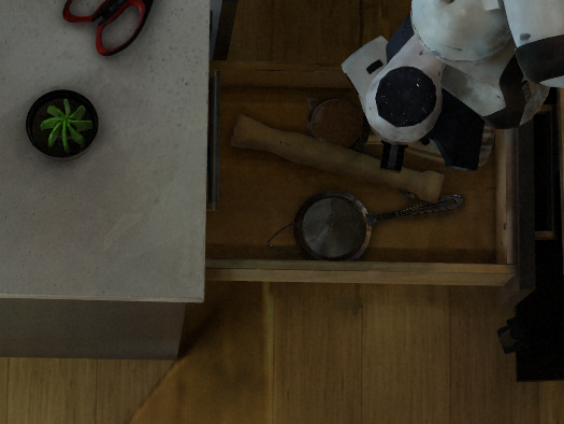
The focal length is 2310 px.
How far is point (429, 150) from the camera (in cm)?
294.3
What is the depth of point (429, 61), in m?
2.62
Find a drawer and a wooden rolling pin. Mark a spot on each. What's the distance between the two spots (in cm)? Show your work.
Drawer: at (214, 94), depth: about 277.9 cm
Wooden rolling pin: at (302, 145), depth: about 296.9 cm
Offset in the image plane: about 13.3 cm
Depth offset = 296.9 - 277.9 = 19.0 cm
Straight-line distance = sqrt(offset in the image plane^2 + depth offset^2) = sqrt(13.3^2 + 19.0^2) = 23.2 cm
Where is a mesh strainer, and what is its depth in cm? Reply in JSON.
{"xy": [346, 217], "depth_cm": 294.3}
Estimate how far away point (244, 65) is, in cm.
293.9
